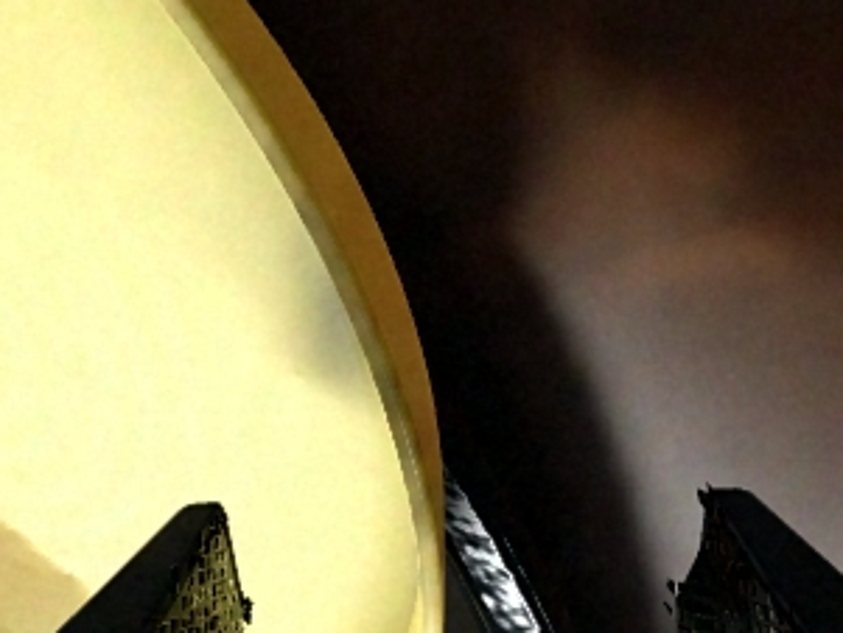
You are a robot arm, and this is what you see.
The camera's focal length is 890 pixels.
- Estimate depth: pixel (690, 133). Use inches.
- 4.6 inches.
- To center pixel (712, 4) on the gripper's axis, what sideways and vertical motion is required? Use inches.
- Right by 1.3 inches / up by 1.7 inches.
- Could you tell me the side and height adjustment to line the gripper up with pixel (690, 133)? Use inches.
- Right by 1.2 inches / up by 1.0 inches.
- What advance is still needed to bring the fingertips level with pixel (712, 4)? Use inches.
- 1.9 inches.
